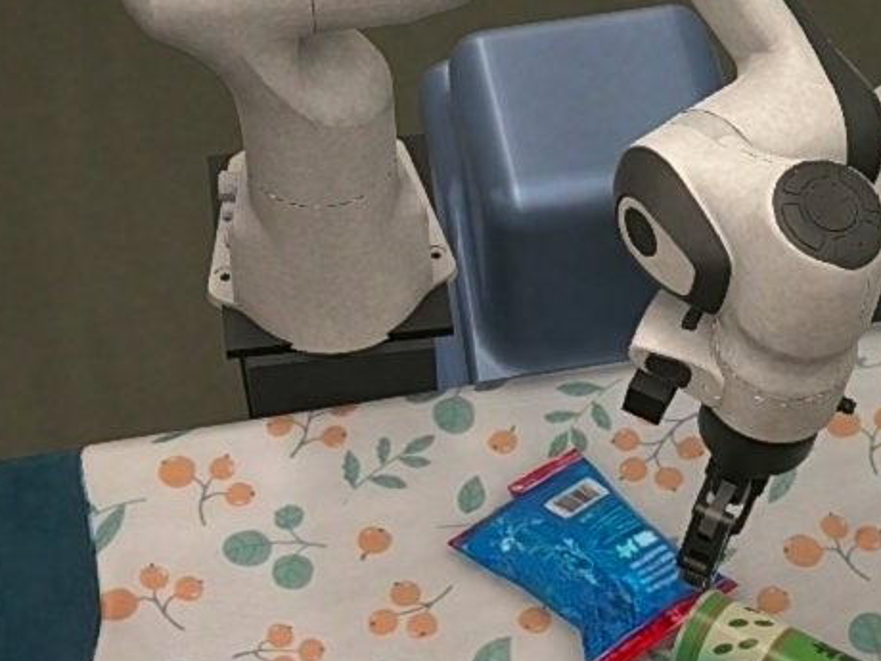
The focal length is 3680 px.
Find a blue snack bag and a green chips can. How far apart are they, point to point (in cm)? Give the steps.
Blue snack bag: pixel (583, 554), depth ≈ 258.4 cm
Green chips can: pixel (747, 650), depth ≈ 248.8 cm
Difference in the image plane ≈ 12.8 cm
Depth difference = 258.4 - 248.8 = 9.6 cm
Distance = √(difference in the image plane² + depth difference²) = √(12.8² + 9.6²) = 16.0 cm
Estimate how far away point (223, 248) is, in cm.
279.3
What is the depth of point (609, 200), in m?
2.815
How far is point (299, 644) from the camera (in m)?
2.575
